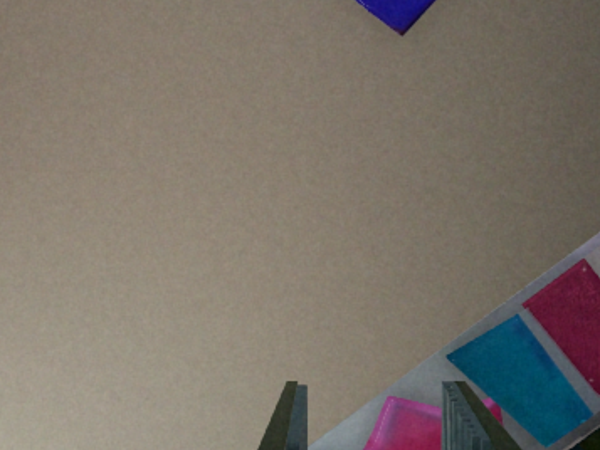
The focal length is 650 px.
**Is pixel (452, 405) less than 23 centimetres out from the lens?**
yes

**If I drew a straight line from pixel (410, 376) to pixel (402, 444), how long would it be? (Unit: cm) Tell me briefly.**
The direct distance between pixel (410, 376) and pixel (402, 444) works out to 3.1 centimetres.

**Which is closer to where the photo was taken from, pixel (410, 376) or pixel (300, 432)? Tell me briefly.**
In the comparison between pixel (410, 376) and pixel (300, 432), the closer to the camera is pixel (300, 432).

**Report the depth value at pixel (578, 400). (Unit: cm) Tell me briefly.**
The z-distance from the camera to pixel (578, 400) is 29.5 centimetres.

**How far does pixel (402, 444) lie from the point of view of this shot? (Unit: cm) Tell me briefly.**
Pixel (402, 444) is at a depth of 29.9 centimetres.

**Estimate how far pixel (557, 430) lies from pixel (575, 256) in the physical scene. (Unit: cm) Tell me briefly.**
The Euclidean distance from pixel (575, 256) to pixel (557, 430) measures 8.5 centimetres.

**How far is pixel (575, 256) from me, looking through this camera? (Unit: cm) Tell me briefly.**
Along the camera's viewing axis, pixel (575, 256) is 28.1 centimetres out.

